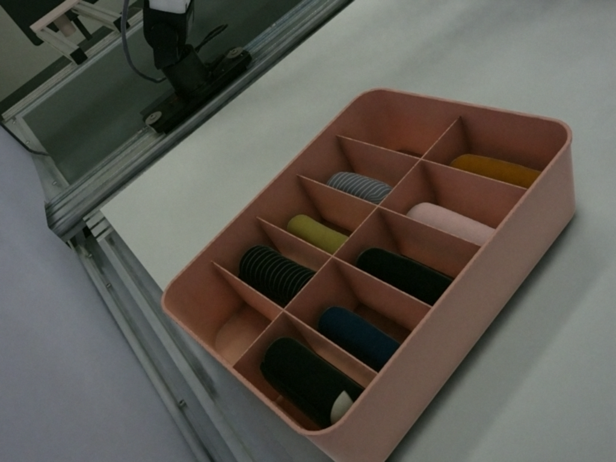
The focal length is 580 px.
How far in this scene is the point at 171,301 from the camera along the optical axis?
0.517m

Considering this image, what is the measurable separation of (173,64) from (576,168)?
0.605 metres

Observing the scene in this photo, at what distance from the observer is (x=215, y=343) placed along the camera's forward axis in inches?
21.92

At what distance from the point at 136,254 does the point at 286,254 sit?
0.798ft

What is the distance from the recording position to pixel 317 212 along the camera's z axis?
1.980ft

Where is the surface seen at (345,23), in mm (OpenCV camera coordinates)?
(59, -325, 903)

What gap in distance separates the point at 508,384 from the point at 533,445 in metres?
0.046

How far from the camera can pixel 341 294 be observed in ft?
1.624

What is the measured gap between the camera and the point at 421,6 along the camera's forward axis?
83.5 cm

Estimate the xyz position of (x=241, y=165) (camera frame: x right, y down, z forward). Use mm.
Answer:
(-87, -86, 758)

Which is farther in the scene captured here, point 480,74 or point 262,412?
point 480,74

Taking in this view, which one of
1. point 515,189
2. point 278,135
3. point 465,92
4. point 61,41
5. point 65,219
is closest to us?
point 515,189

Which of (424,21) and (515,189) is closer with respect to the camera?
(515,189)

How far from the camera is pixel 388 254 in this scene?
46.7 centimetres

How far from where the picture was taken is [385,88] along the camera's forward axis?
1.902ft

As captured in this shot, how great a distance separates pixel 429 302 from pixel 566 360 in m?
0.101

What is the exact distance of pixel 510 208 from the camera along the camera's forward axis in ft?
1.527
